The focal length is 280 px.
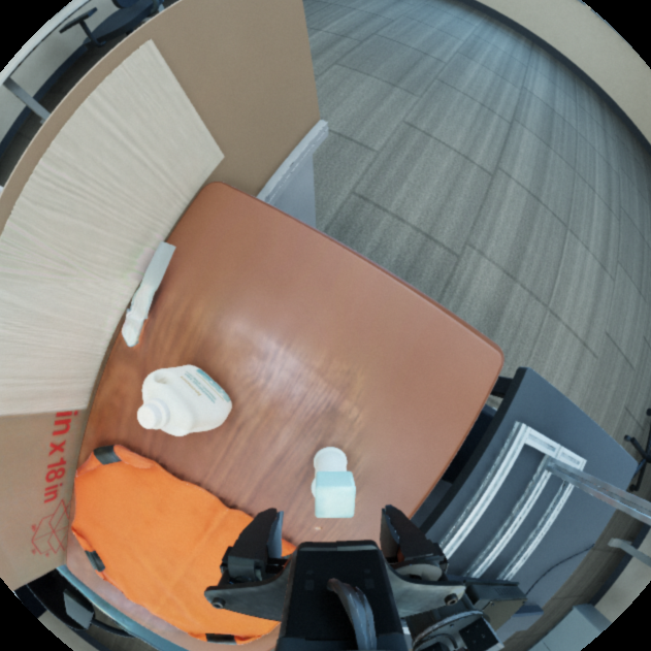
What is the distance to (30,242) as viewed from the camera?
0.107 metres

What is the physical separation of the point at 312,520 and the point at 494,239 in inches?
47.75

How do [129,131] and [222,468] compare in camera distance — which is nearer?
[129,131]

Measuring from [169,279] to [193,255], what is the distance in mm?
32

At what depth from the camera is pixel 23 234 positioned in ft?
0.325

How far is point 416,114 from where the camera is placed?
1.055 m

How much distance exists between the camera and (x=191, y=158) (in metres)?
0.206

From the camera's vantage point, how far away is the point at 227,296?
234 mm

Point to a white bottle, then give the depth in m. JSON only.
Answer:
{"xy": [192, 399], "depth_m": 0.172}

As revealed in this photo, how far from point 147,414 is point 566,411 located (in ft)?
1.567

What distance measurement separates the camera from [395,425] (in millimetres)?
230

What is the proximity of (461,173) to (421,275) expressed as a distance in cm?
54.7

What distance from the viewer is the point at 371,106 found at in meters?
1.053

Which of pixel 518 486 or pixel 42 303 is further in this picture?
pixel 518 486

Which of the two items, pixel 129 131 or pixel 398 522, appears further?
pixel 129 131

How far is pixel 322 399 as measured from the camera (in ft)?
0.756

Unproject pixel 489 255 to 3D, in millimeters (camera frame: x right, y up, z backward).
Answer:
(678, 290, -1019)

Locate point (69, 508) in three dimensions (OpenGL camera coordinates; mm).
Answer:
(-357, -255, -221)

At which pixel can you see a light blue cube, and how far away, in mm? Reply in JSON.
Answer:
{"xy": [342, 493], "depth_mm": 154}
